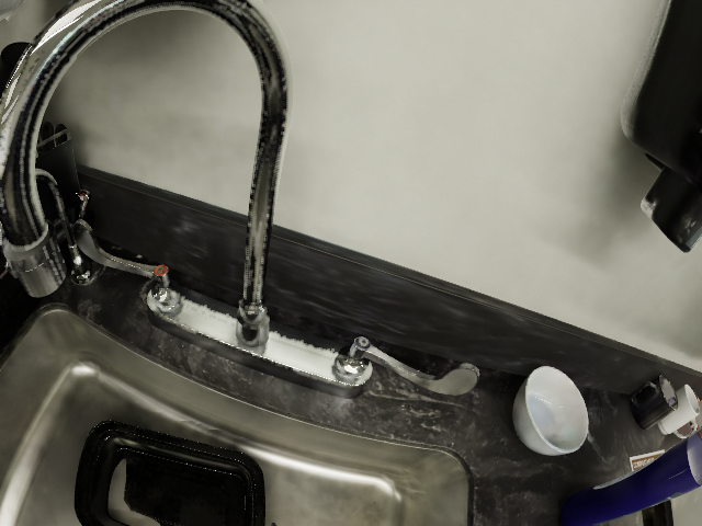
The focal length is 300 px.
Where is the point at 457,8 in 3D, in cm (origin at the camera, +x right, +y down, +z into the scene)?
(7.3, -17.5, 14.7)

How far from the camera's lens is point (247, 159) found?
24.8cm

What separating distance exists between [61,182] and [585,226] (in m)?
0.555

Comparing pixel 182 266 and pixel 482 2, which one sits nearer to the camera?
pixel 482 2

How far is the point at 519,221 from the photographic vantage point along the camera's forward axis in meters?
0.243

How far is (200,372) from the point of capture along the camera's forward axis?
257mm

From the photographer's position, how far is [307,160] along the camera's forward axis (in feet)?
0.793

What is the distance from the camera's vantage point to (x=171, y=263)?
0.329 metres

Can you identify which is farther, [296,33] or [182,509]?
[182,509]

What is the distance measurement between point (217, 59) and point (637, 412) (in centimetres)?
79.3

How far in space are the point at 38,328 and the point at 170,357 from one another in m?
0.209

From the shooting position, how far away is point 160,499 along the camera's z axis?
0.239 meters

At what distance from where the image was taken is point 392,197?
25.2cm

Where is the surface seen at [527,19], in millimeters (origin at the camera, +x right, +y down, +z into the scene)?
(124, -172, 139)

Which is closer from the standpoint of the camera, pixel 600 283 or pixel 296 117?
pixel 296 117

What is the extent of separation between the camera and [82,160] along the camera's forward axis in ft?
0.874

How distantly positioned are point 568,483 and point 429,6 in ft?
1.696
